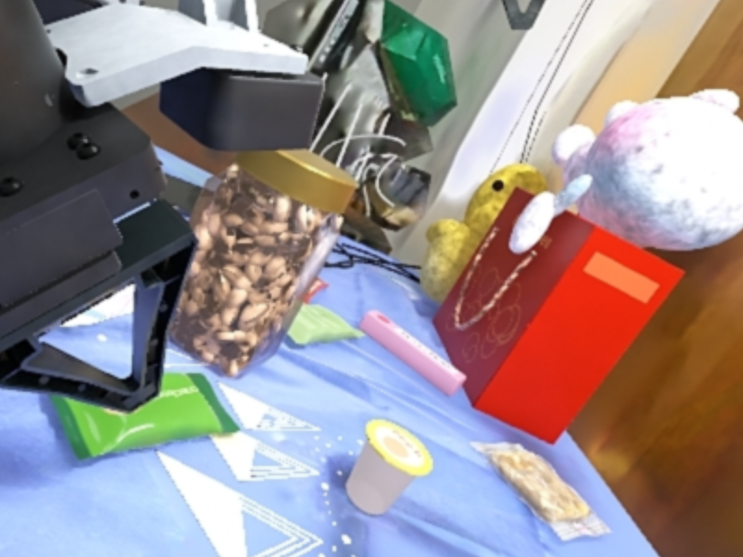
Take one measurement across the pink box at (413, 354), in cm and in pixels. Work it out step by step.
Actual size: about 10.7 cm
Endpoints: (364, 317), (458, 387)
Apparent size = sqrt((458 - 364)^2 + (387 - 317)^2) = 117 px
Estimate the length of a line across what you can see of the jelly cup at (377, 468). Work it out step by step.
Actual size: about 4.9 cm
Endpoints: (349, 497), (412, 434)
Apparent size = sqrt((412 - 349)^2 + (497 - 434)^2) = 89 px
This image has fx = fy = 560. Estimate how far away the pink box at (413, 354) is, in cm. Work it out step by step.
Depth = focal length * actual size / apparent size = 560 * 10.7 / 117 = 51.2 cm
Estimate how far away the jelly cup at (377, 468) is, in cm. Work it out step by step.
Depth = focal length * actual size / apparent size = 560 * 4.9 / 89 = 30.8 cm
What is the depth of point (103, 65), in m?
0.14
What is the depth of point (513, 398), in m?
0.49
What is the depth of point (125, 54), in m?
0.15
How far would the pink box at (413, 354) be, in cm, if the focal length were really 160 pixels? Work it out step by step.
Depth = focal length * actual size / apparent size = 160 * 10.7 / 117 = 14.6 cm
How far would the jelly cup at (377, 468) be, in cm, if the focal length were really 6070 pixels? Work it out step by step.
Depth = focal length * actual size / apparent size = 6070 * 4.9 / 89 = 334.2 cm
